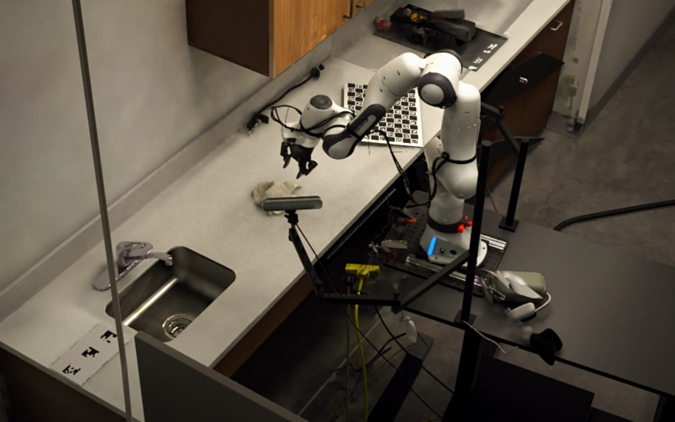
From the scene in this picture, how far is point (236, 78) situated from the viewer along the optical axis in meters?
3.91

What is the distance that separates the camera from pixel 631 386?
4.30 meters

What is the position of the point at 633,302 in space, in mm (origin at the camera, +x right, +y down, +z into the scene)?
(972, 302, 3520)

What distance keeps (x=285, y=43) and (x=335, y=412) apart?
1.47 m

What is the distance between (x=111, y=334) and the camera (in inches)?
127.33

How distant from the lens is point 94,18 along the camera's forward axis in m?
3.11

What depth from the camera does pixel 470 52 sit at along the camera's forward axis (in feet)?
14.84

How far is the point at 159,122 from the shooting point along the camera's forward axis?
359.4cm

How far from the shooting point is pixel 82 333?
323.5 cm

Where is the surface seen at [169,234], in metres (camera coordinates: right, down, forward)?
(-0.563, 0.078, 3.588)

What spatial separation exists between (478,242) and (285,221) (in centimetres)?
76.2

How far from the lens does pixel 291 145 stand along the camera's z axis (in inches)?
139.94

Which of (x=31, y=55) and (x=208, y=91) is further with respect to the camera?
(x=208, y=91)

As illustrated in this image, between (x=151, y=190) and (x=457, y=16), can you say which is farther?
(x=457, y=16)

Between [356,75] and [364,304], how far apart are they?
1.55m

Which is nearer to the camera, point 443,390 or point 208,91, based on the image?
point 208,91

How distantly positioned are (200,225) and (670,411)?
1.69 metres
